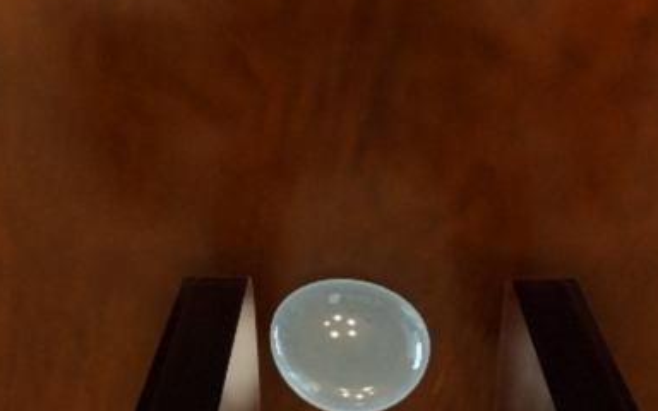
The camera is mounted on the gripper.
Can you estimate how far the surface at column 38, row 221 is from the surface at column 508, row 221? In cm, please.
5.5 cm
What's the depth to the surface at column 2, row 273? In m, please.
Roughly 0.102 m.
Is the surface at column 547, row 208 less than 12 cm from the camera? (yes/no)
Yes.
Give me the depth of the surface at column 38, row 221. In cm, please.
It's 9.9 cm away.
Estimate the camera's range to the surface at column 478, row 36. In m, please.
I'd say 0.089 m.
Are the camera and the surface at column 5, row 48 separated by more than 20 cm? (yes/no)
No.
